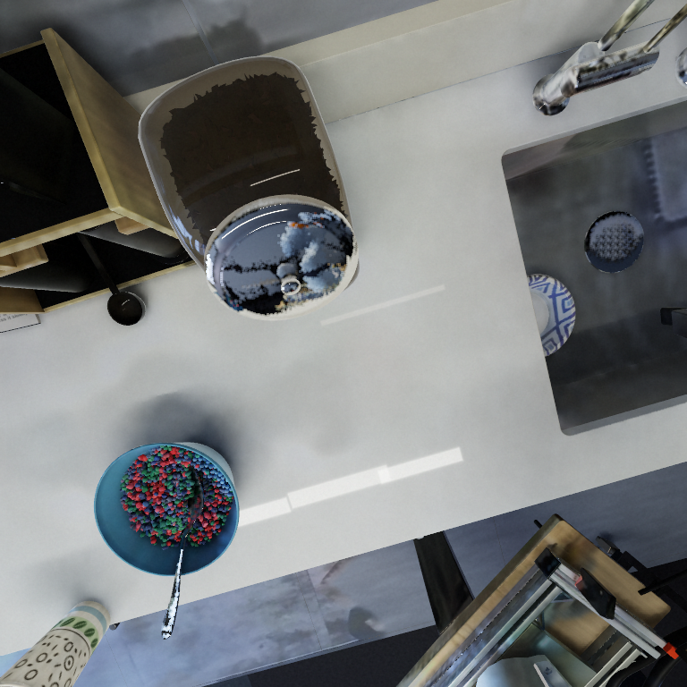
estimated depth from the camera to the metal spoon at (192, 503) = 41.4 centimeters
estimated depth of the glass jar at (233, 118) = 21.2 centimeters
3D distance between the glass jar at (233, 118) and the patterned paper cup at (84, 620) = 65.6 centimeters
